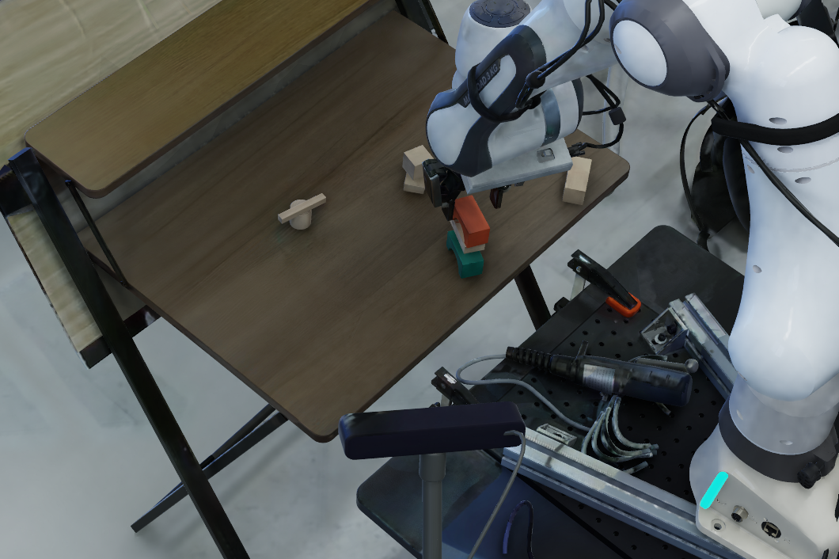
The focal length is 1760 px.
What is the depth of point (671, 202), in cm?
334.4
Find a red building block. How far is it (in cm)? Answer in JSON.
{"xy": [468, 218], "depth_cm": 227.0}
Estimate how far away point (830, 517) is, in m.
1.879
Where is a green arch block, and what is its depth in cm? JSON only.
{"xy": [472, 268], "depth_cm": 228.8}
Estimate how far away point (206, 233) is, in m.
2.337
